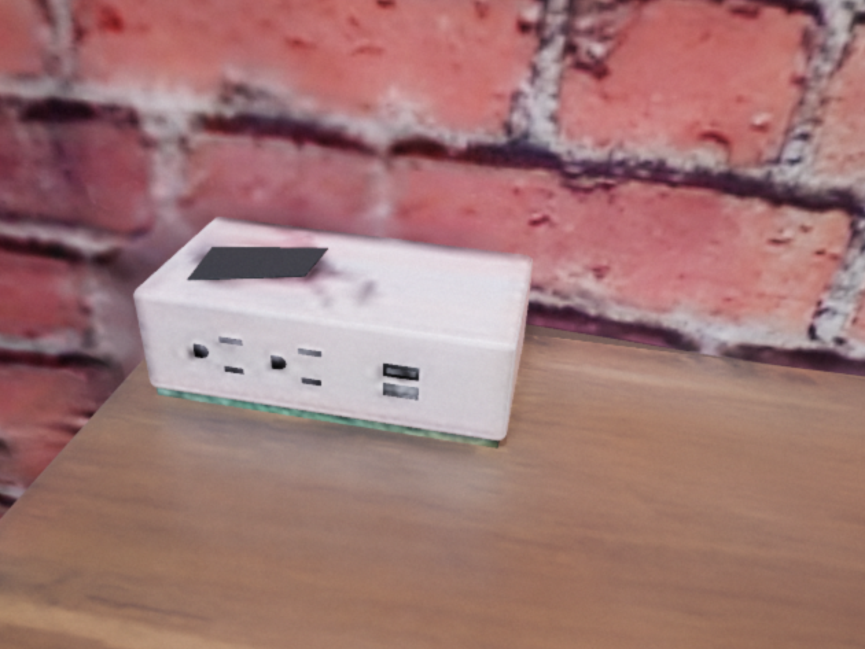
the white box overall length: 140 mm
